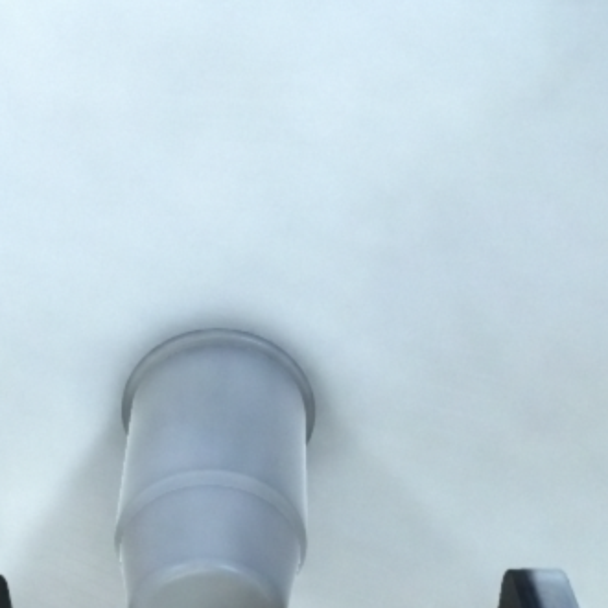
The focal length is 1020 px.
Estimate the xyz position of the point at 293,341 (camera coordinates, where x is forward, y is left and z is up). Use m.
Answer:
(0.240, 0.002, -0.009)

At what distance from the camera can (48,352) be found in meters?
0.24

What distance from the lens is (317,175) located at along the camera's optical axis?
0.725 ft

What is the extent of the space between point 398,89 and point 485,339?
0.212ft

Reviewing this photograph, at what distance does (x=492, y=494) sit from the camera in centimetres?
26.4

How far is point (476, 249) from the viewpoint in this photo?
231 millimetres

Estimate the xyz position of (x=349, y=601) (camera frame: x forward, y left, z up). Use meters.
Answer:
(0.279, -0.012, -0.082)

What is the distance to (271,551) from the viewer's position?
18.8 cm

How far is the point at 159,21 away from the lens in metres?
0.20

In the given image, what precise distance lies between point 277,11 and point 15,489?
0.14 metres

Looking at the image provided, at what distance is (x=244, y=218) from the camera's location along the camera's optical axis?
0.23m

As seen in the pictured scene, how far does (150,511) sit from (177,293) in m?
0.06

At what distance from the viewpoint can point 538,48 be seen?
21.0 centimetres

